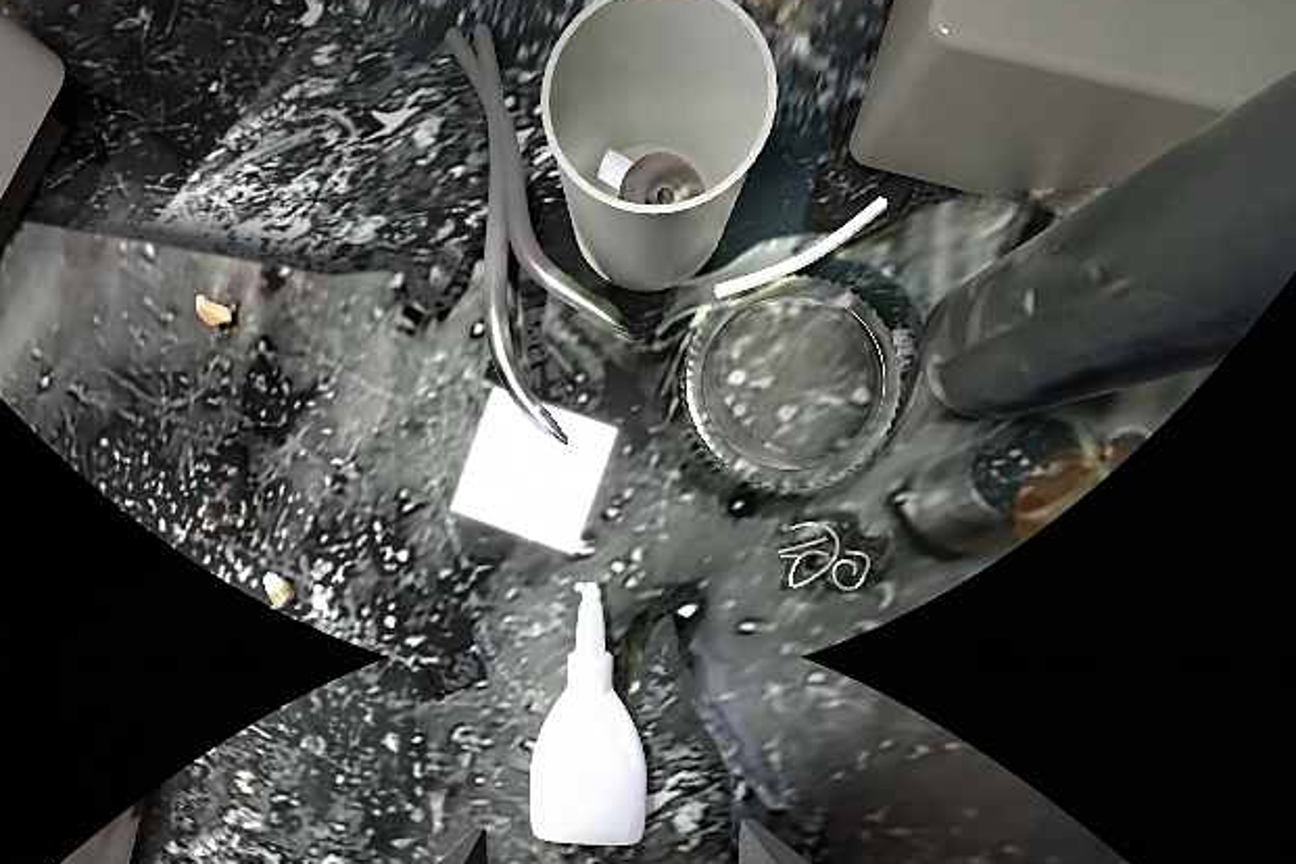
Input: i wonder if the white bottle seen at [604, 808] is wider than 0.025 m
(Y/N)
Output: Y
Input: Estimate depth: the thin white curved strip seen at [819, 249]. In m, please. Number only.
Output: 0.172
Input: Quick one: depth of the crossed grey rods seen at [506, 193]? In m, please. Number only.
Output: 0.180
Input: Which of these two is further from the camera: the cup seen at [691, 36], the white bottle seen at [604, 808]?
Output: white bottle
